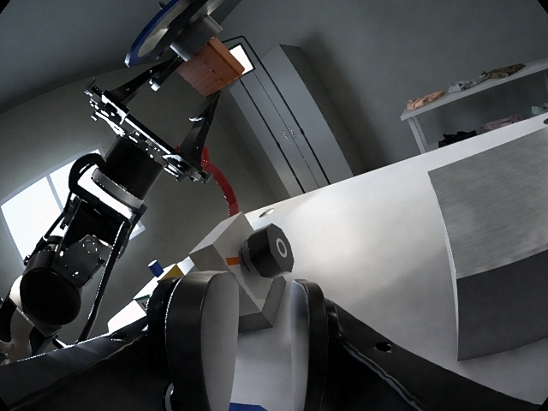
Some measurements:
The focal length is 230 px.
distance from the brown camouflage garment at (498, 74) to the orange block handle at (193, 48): 1.90m
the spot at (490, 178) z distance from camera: 0.12m
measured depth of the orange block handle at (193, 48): 0.15m
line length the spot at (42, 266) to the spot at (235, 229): 0.22m
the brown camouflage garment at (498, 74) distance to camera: 0.84m
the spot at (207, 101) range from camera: 0.23m
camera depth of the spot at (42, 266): 0.12m
